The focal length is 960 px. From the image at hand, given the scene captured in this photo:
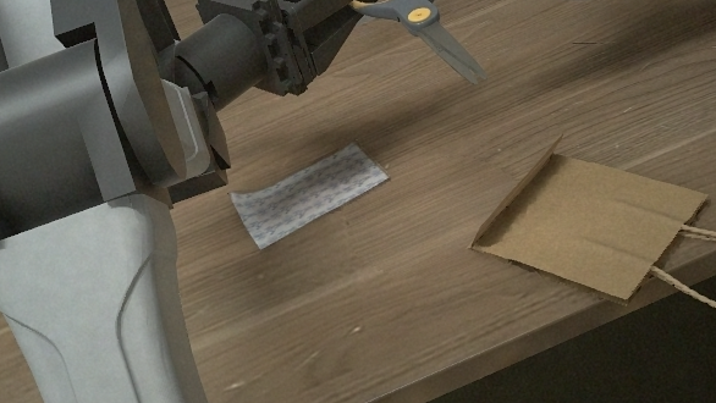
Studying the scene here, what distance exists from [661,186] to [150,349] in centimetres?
46.8

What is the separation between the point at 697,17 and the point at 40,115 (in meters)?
0.670

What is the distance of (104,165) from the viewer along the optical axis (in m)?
0.335

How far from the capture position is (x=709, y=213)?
2.210 ft

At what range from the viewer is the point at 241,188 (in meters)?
0.834

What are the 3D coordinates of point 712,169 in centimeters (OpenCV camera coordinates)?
(26.0, -2.4, 70.5)

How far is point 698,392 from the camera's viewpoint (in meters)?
1.538

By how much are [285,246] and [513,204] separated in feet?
0.599

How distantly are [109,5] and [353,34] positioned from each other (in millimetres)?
634

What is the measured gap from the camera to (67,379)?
0.332 metres

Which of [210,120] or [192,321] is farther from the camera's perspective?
[192,321]

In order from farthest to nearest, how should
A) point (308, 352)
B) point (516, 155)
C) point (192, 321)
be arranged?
point (516, 155) → point (192, 321) → point (308, 352)

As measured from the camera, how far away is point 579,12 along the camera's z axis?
0.903 metres

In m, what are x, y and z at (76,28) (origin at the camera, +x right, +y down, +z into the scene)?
(-0.105, -0.064, 0.356)

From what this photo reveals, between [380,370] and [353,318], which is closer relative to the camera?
[380,370]

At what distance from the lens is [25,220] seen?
0.352m

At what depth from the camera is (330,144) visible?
849mm

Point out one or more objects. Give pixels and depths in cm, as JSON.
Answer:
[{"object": "white rectangular packet", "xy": [296, 194], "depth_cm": 80.2}, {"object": "brown paper bag", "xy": [590, 227], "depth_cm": 68.0}]
